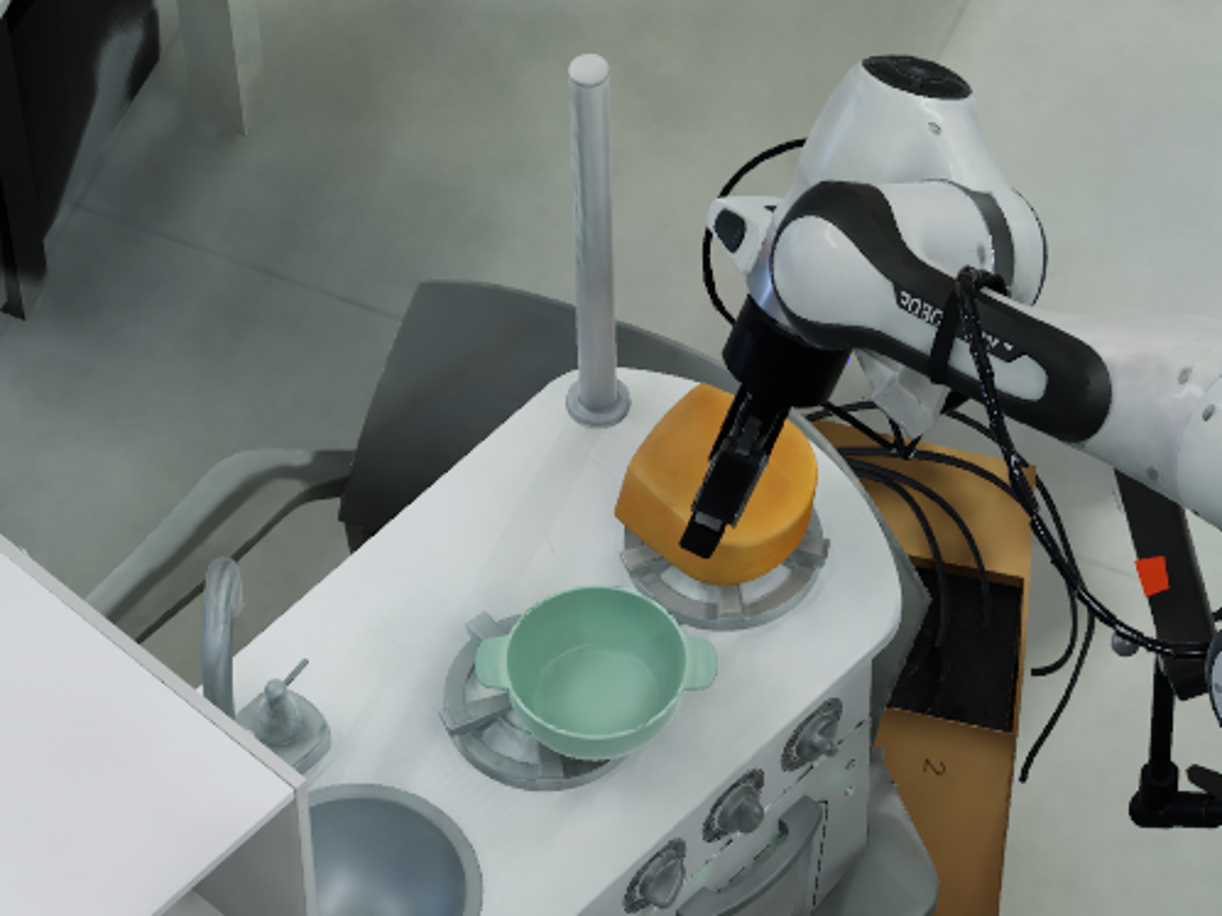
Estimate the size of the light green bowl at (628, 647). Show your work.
Actual size ≈ 12.1 cm
Opposite edges: (527, 729), (658, 604)
Size in the image = √((658 − 527)² + (729 − 604)²) = 181 px
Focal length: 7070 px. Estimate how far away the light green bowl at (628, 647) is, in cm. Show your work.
Depth = focal length × actual size ÷ size in the image = 7070 × 12.1 ÷ 181 = 472.6 cm
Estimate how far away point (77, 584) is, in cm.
573.7
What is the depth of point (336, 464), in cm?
502.6
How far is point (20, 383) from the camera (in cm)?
584.9
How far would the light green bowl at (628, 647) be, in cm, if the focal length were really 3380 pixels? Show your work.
Depth = focal length × actual size ÷ size in the image = 3380 × 12.1 ÷ 181 = 226.0 cm
